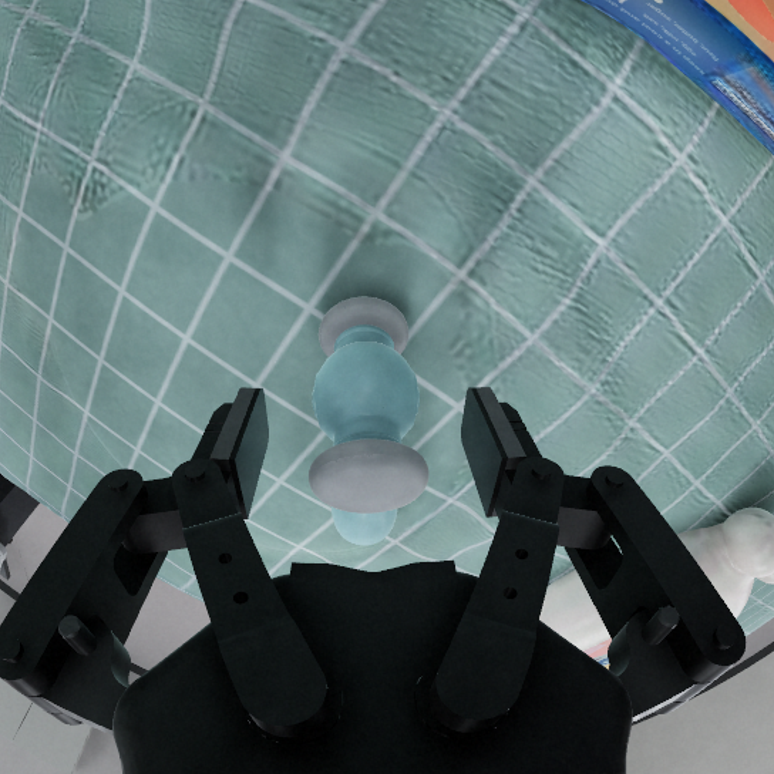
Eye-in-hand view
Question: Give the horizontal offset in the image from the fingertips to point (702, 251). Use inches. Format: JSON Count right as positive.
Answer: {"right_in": 5.5}

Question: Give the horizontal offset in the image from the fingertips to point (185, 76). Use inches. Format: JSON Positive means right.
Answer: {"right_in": -2.6}

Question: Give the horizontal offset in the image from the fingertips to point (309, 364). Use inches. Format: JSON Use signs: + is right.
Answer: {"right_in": -0.9}

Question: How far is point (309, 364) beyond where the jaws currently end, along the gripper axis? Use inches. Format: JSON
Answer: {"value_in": 2.0}

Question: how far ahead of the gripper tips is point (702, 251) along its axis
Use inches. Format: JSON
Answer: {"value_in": 1.0}

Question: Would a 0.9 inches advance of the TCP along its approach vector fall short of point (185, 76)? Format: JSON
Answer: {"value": true}

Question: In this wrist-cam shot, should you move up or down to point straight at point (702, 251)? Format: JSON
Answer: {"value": "up"}

